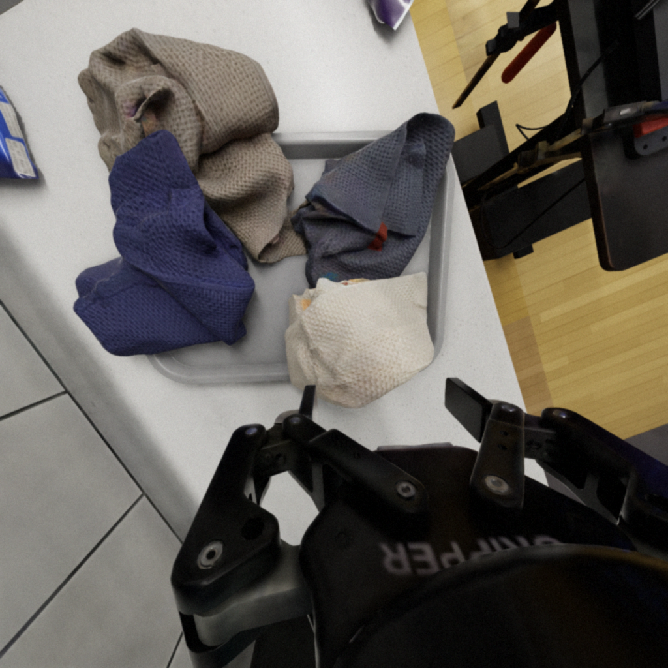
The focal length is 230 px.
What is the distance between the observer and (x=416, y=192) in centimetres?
26.3

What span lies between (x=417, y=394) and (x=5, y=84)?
2.112ft

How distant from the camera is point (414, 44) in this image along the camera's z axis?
26.4 centimetres

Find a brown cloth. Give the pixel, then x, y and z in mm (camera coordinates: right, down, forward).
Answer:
(186,83), at (-133, -226, 207)

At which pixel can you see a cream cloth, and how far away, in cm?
(359, 325), 23.9 cm

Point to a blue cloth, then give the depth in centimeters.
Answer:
(174, 246), 24.3 centimeters

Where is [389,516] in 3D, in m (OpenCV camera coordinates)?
(0.015, 0.051, 0.064)

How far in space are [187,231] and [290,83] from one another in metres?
0.217

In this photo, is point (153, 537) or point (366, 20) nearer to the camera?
point (366, 20)

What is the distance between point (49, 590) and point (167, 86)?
20.98 inches

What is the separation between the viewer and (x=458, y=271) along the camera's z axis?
0.318 meters

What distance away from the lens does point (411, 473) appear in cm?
7.8

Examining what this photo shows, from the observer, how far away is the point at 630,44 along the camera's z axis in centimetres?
29.0

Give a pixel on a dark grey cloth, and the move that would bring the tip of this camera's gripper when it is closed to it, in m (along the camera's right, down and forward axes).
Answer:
(354, 228), offset (-0.007, -0.160, 0.101)

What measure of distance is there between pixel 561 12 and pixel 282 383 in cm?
62.1

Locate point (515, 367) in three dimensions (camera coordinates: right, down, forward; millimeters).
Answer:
(989, 183, 1253)

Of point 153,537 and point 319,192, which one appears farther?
point 153,537

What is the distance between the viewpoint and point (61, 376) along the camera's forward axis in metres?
0.342

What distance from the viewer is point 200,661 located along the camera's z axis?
5.2 centimetres

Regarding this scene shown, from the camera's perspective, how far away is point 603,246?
1.175 ft

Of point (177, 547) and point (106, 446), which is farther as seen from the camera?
point (177, 547)
